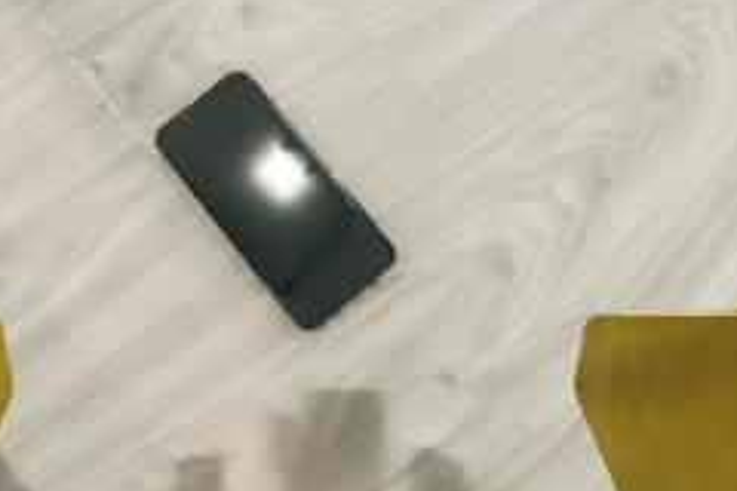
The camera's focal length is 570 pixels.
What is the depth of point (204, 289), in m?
0.321
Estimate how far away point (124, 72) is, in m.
0.342
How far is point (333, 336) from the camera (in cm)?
31.6
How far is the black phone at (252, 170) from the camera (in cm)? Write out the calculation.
Actual size: about 14.8 cm
Edge pixels: (195, 98), (354, 297)
Apparent size = sqrt((354 - 195)^2 + (297 - 98)^2) = 255 px
Distance = focal length * actual size / apparent size = 570 * 14.8 / 255 = 33.1 cm
